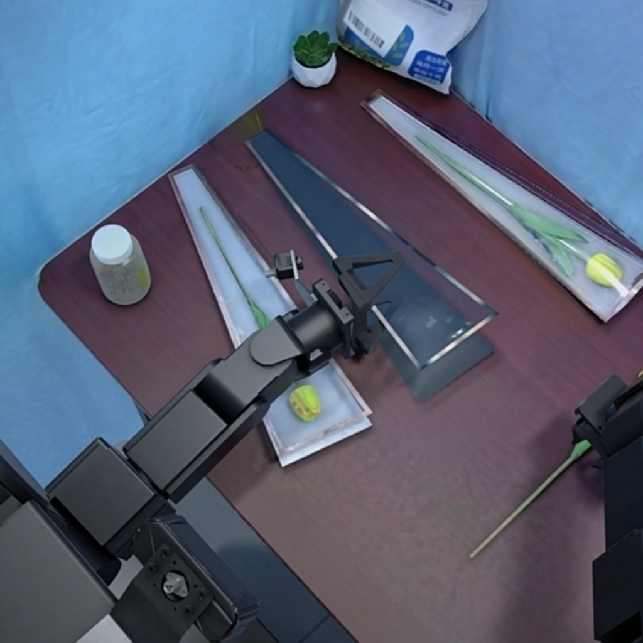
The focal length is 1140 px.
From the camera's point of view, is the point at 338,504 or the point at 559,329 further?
the point at 559,329

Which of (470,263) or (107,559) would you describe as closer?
(107,559)

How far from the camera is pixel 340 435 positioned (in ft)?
4.422

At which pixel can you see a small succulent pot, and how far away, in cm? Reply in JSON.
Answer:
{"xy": [310, 52], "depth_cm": 151.0}

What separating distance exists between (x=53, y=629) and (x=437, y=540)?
615mm

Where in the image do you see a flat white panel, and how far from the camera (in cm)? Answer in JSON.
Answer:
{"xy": [248, 282], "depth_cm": 141.7}

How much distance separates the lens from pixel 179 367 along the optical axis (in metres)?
1.392

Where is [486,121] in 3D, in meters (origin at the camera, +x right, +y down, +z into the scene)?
(0.223, -0.271, 1.539)

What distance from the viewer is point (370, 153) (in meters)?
1.520

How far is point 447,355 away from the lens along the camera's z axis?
4.562 ft

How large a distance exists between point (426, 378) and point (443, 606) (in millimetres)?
274

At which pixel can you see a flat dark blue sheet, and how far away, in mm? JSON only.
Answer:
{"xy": [432, 307], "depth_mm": 1335}

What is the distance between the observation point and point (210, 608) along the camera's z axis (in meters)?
0.732

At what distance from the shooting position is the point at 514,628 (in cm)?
125.5

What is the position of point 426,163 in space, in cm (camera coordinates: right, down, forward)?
(14.0, -21.0, 151.1)

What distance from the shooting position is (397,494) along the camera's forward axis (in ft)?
4.334

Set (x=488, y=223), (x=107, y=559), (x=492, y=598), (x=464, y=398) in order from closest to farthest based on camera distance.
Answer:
(x=107, y=559)
(x=492, y=598)
(x=464, y=398)
(x=488, y=223)

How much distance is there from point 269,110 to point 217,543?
85.7cm

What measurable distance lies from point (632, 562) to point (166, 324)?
0.679 m

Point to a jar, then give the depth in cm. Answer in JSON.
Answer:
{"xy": [117, 283], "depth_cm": 136.8}

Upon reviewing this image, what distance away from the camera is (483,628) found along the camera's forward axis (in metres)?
1.255
